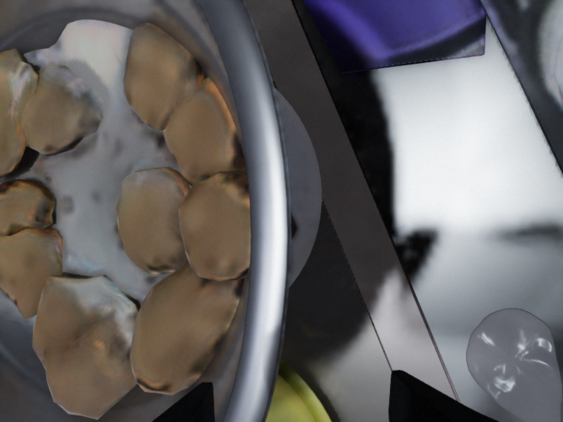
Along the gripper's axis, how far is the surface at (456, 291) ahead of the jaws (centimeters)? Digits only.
23.2
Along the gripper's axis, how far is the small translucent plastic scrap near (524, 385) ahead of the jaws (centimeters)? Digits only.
19.1
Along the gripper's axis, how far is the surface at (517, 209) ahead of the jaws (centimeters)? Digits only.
22.9
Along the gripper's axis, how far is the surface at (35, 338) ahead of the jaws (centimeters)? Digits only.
16.8
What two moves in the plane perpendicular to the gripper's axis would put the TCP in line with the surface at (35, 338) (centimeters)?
16.5 to the left / 8.3 down
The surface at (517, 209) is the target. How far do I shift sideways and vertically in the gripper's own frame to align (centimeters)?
16.8 to the right / 1.3 down
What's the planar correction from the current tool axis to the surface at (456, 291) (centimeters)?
13.1 to the right / 8.0 down
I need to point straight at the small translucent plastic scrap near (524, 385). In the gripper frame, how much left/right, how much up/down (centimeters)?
17.1 to the right / 13.5 down
